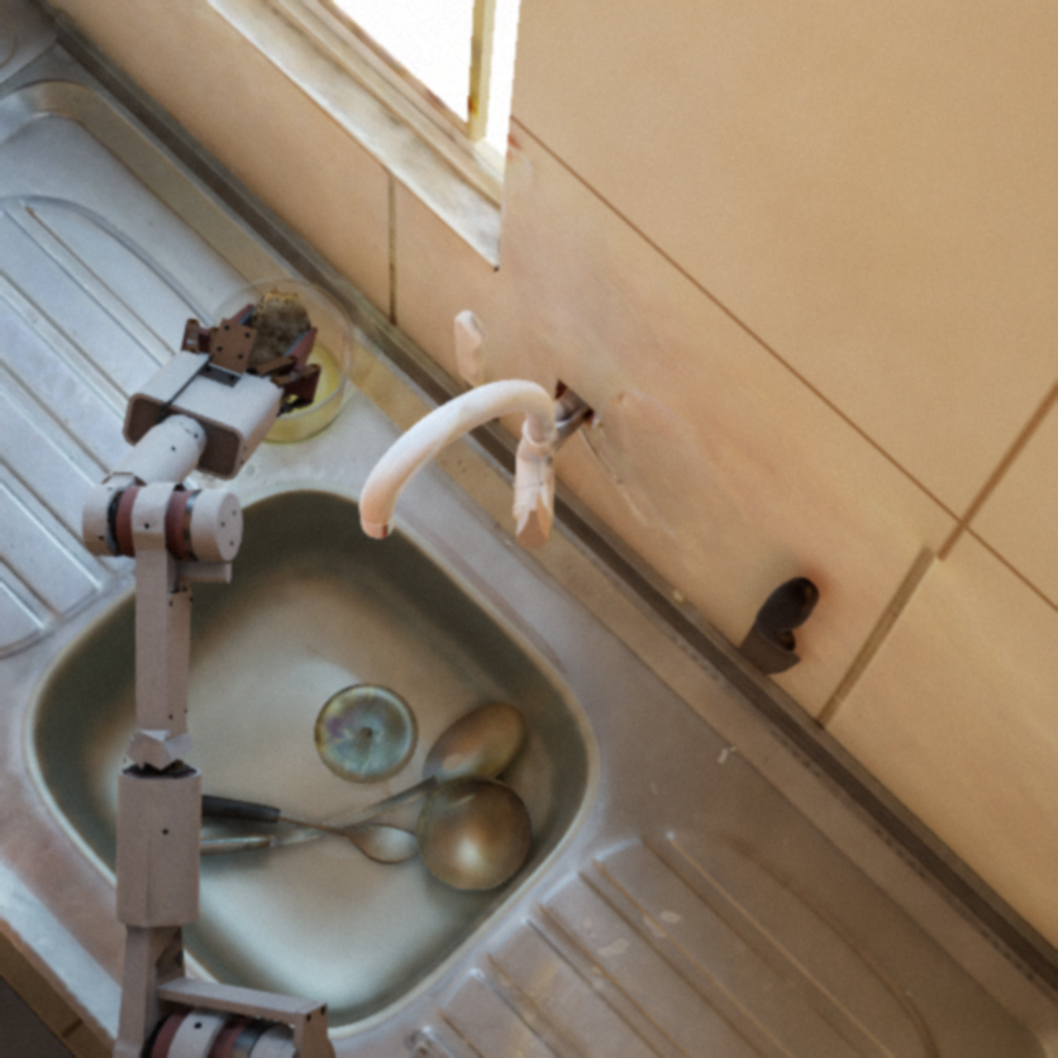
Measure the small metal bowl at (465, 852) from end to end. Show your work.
Physical span ≈ 9.2 cm
Edge pixels: (433, 873), (514, 792)
Apparent span = sqrt((514 - 433)^2 + (873 - 792)^2) = 115 px
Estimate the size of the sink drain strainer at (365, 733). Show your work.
Physical span ≈ 8.6 cm
Edge pixels: (314, 733), (418, 733)
Apparent span = 418 - 314 = 104 px
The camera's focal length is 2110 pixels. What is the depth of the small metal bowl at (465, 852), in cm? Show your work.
Depth = focal length * physical span / apparent span = 2110 * 9.2 / 115 = 168.8 cm
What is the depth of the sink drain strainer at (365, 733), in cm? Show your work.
Depth = focal length * physical span / apparent span = 2110 * 8.6 / 104 = 174.5 cm
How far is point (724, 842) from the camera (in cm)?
160.7
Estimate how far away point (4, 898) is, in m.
1.555
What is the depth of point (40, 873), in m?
1.568
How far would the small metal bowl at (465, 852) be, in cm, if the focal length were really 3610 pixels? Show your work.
Depth = focal length * physical span / apparent span = 3610 * 9.2 / 115 = 288.8 cm
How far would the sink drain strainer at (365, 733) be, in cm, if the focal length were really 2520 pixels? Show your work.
Depth = focal length * physical span / apparent span = 2520 * 8.6 / 104 = 208.4 cm
